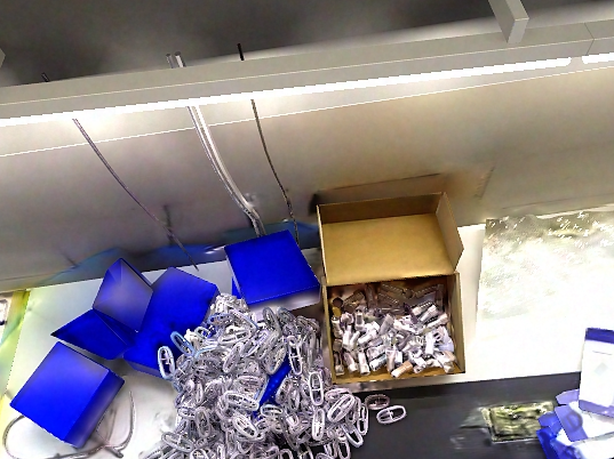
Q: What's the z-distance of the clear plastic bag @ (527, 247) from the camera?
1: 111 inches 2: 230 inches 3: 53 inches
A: 3: 53 inches
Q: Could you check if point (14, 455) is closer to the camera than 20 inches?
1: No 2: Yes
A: 1: No
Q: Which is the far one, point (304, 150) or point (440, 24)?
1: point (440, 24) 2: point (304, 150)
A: 2: point (304, 150)
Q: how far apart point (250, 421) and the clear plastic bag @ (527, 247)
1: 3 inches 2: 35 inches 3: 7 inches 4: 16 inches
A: 2: 35 inches
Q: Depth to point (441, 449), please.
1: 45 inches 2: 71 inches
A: 1: 45 inches
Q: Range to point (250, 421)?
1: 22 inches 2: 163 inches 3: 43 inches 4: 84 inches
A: 3: 43 inches
